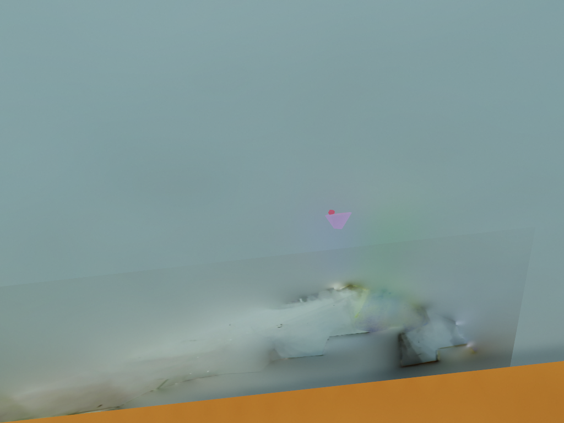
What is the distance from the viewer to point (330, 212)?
364.2 cm

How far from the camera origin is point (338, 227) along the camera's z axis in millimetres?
3714

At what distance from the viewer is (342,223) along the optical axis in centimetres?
369.8

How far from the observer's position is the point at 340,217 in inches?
143.92

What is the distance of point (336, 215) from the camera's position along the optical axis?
3.647 m

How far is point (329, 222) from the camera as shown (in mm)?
3690

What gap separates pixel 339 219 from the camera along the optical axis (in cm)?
366.8

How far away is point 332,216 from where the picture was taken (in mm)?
3648

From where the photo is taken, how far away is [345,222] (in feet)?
12.138
